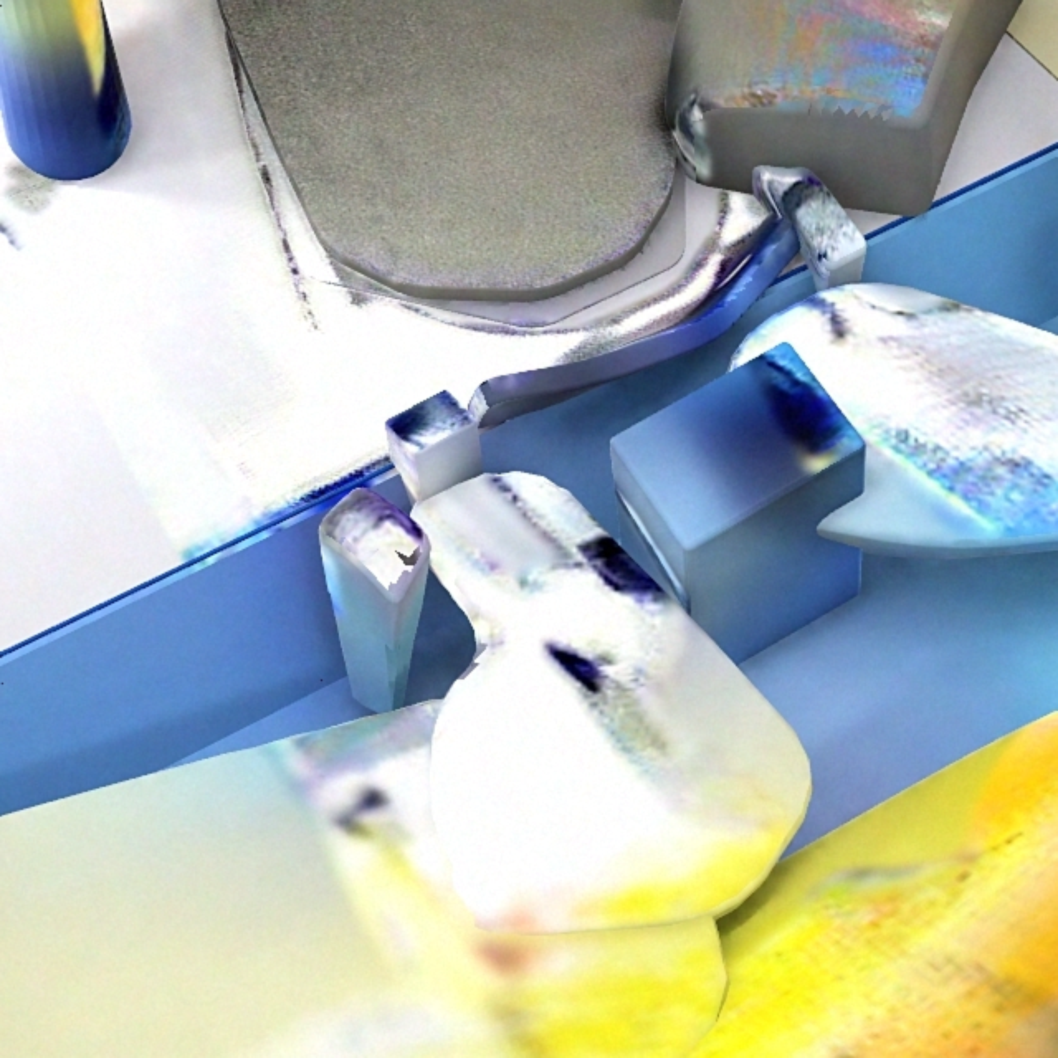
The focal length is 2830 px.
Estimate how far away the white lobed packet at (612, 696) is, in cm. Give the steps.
Actual span ~ 13.6 cm
Opposite edges: (438, 709), (756, 687)
Span in pixels = sqrt((756 - 438)**2 + (709 - 687)**2) = 319 px
Depth = focal length * actual span / span in pixels = 2830 * 13.6 / 319 = 120.7 cm
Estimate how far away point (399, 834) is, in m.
1.16
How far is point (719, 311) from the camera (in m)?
1.32
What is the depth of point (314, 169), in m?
1.38
